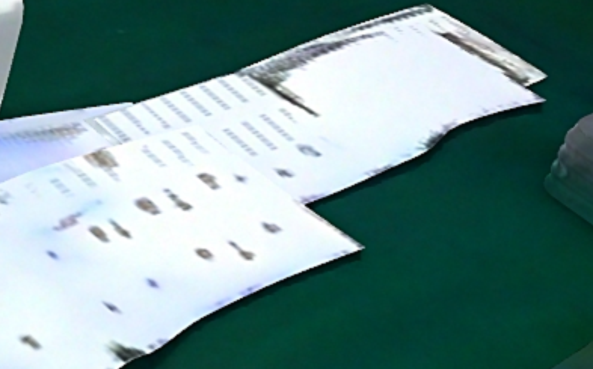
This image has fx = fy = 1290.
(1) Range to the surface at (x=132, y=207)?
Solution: 682mm
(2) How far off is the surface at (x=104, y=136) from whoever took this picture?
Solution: 733mm
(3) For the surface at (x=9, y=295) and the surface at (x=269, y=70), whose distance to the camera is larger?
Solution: The surface at (x=269, y=70)
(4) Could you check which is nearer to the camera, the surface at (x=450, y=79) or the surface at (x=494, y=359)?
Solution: The surface at (x=494, y=359)
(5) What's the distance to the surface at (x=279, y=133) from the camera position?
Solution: 783mm
